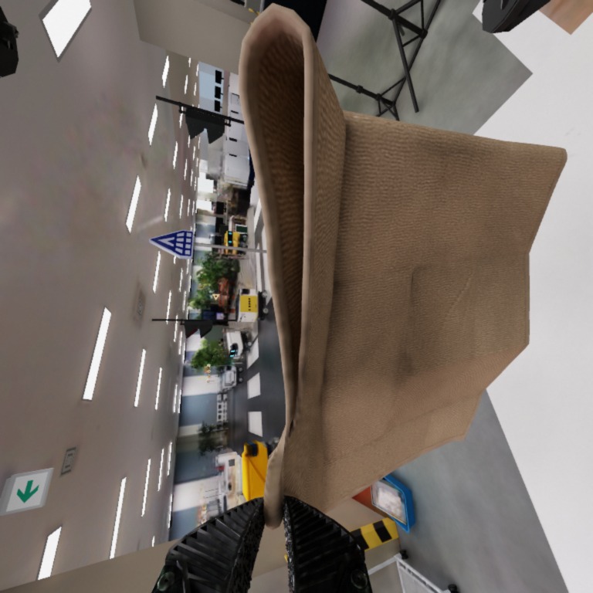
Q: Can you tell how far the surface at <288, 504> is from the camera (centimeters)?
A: approx. 11.2 cm
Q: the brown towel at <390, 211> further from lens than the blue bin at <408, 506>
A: no
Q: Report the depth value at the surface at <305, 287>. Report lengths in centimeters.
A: approx. 8.5 cm
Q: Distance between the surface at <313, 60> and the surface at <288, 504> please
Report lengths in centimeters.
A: approx. 16.7 cm
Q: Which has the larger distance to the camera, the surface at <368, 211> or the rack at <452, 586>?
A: the rack at <452, 586>
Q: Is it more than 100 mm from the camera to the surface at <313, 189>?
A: no
